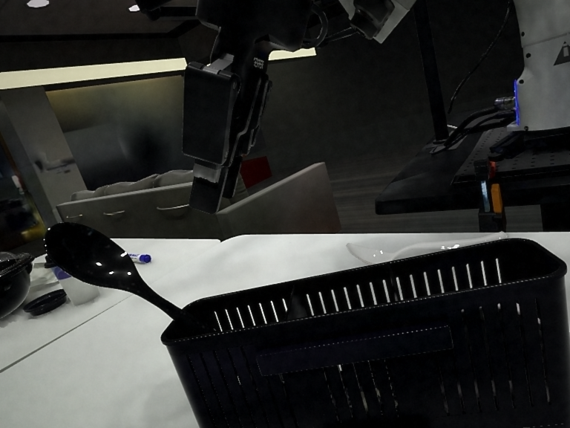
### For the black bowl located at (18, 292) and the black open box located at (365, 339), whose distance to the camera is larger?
the black bowl

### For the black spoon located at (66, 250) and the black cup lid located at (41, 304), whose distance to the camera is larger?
the black cup lid

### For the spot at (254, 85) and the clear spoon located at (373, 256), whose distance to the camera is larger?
the clear spoon located at (373, 256)

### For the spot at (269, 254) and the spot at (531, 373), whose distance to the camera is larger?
the spot at (269, 254)

